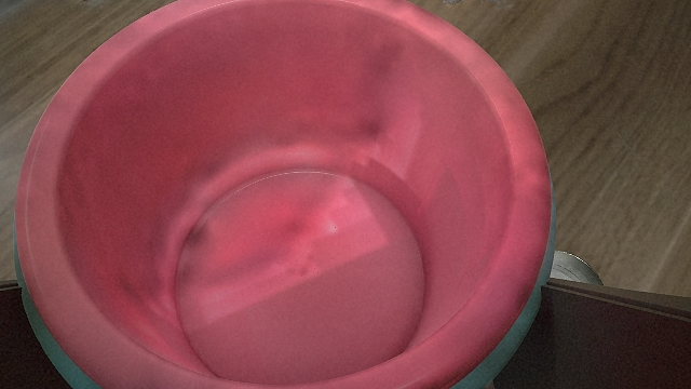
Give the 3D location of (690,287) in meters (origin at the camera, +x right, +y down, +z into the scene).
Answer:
(0.151, 0.041, 0.245)

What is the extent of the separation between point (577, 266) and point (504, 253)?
0.190 meters

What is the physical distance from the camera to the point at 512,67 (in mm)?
306

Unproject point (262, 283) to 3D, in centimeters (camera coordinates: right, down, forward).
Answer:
(-1.7, 1.8, 11.3)

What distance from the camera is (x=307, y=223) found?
0.393 feet

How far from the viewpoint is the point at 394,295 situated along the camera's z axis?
0.369 ft

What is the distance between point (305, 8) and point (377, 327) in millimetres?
60

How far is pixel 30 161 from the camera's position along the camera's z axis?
0.073 metres

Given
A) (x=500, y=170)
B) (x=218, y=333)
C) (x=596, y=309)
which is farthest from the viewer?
(x=218, y=333)

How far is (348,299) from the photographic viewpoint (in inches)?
4.39

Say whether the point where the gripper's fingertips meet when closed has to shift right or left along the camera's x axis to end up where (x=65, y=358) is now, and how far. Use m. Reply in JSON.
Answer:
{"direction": "left", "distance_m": 0.024}

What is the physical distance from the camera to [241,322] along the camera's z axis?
0.357ft

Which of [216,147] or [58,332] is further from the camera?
[216,147]

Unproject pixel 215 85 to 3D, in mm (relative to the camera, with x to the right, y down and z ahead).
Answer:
(-23, -19, 99)

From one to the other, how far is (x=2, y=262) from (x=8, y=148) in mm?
61

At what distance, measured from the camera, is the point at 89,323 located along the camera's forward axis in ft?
0.205

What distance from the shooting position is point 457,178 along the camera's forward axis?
0.311 ft

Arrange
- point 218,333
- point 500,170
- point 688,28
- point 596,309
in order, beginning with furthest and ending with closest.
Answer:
point 688,28 → point 218,333 → point 500,170 → point 596,309

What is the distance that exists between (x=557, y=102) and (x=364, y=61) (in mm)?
226

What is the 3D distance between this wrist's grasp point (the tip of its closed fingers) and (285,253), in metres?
0.016

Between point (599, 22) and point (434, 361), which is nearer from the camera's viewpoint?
point (434, 361)

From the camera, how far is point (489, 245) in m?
0.076

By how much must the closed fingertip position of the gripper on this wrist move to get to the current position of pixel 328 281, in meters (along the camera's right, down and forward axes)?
(0.005, 0.000, 0.011)

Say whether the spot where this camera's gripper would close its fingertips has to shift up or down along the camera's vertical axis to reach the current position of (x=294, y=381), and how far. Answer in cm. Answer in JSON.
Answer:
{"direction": "down", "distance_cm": 1.7}

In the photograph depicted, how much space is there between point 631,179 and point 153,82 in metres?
0.249

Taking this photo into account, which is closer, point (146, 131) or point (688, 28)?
point (146, 131)
